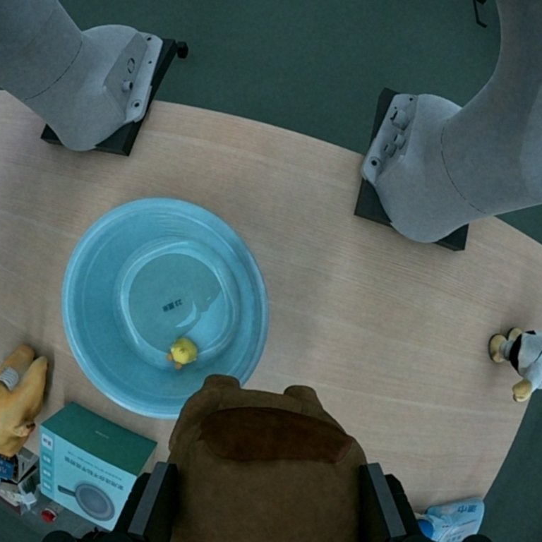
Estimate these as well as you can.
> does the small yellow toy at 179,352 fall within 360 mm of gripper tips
Yes
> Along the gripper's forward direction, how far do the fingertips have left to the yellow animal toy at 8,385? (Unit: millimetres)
175 mm ahead.
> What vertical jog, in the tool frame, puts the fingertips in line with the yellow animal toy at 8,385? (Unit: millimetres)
Move 112 mm down.
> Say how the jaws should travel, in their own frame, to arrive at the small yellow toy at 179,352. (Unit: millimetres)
Move the gripper 113 mm to the left, 66 mm down and 249 mm forward.
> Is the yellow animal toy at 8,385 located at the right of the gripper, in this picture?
No
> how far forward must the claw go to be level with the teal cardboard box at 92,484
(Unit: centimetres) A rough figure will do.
About 15 cm, forward only.
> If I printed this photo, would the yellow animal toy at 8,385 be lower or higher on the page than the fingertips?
The yellow animal toy at 8,385 is higher in the photo.
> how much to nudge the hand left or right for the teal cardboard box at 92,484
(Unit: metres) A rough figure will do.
0.24 m to the left, roughly.
